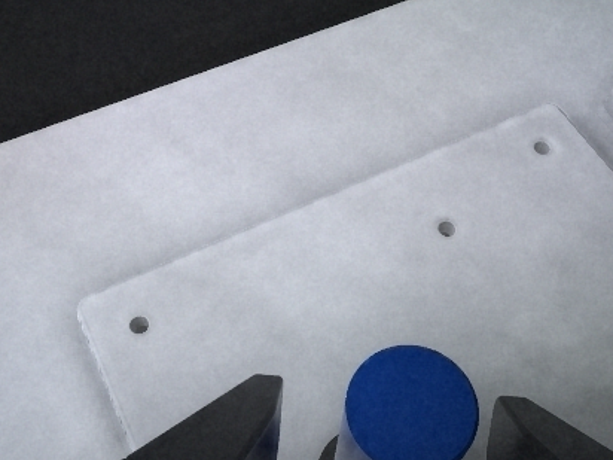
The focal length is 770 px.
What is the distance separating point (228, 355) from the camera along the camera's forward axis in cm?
13.7

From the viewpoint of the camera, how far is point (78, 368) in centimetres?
14.5

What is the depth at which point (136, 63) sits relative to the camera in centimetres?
19.4

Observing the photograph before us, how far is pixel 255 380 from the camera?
0.102 m

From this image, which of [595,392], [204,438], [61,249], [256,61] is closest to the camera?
[204,438]

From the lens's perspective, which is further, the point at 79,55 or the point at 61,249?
the point at 79,55

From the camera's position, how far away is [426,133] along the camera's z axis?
0.575 ft

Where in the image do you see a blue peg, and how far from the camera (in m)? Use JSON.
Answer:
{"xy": [408, 410], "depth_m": 0.091}

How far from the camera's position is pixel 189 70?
193 mm

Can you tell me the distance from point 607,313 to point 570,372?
1.5 cm

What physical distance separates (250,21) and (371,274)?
0.088m

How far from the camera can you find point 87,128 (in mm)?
174

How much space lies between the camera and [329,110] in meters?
0.178

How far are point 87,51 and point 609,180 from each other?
0.128 meters

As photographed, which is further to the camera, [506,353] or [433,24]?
[433,24]

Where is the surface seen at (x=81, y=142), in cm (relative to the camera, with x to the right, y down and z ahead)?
(-5.0, -1.9, 17.2)

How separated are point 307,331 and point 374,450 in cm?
5.2

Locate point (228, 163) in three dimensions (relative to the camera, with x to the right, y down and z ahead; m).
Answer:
(-0.017, -0.015, 0.170)
